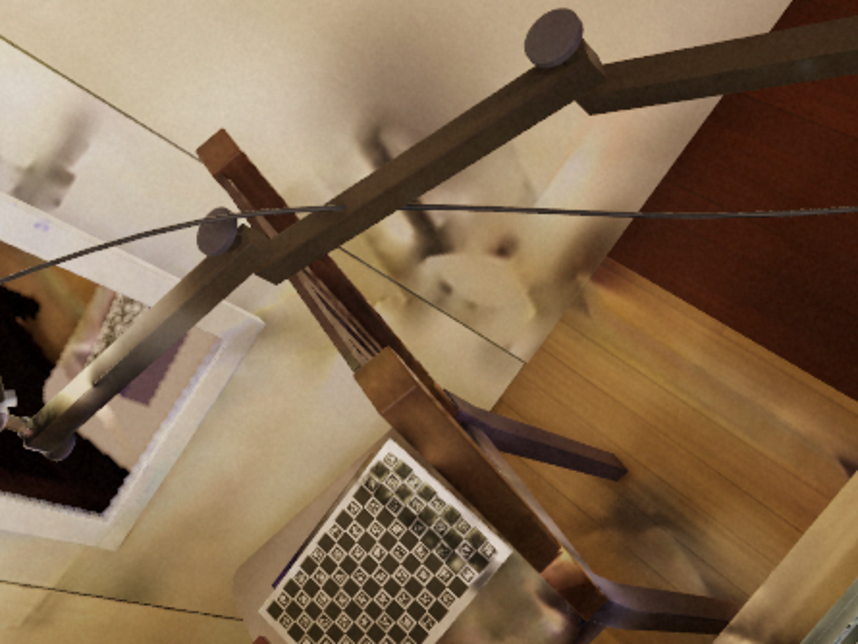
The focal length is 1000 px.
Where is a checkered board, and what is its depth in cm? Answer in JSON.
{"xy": [365, 573], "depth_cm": 115.8}
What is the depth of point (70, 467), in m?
1.254
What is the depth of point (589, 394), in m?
1.632
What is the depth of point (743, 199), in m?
1.562
